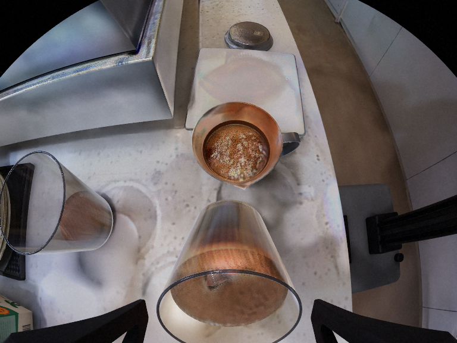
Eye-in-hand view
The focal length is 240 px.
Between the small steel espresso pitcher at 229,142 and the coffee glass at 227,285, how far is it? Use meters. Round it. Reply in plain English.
0.12 m
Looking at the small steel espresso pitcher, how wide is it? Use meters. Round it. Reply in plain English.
Somewhere near 0.07 m.
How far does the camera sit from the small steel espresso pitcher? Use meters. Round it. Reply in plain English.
Depth: 0.21 m.
